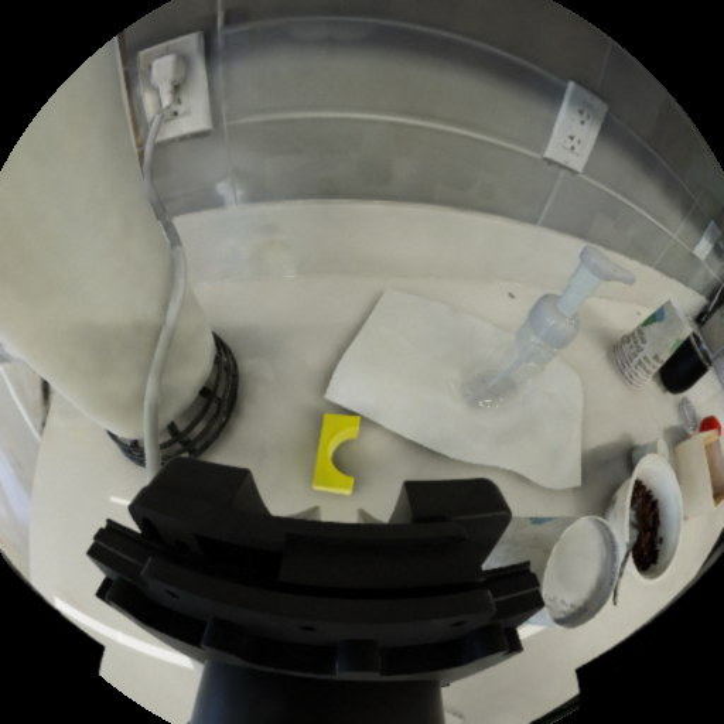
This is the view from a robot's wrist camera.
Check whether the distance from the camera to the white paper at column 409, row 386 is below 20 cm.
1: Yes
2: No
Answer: 2: No
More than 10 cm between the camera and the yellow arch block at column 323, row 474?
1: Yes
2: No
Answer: 1: Yes
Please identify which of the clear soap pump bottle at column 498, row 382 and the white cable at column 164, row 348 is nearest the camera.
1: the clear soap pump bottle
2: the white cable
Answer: 2: the white cable
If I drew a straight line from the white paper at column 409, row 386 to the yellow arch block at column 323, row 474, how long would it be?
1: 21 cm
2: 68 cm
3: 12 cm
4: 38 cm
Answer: 3: 12 cm
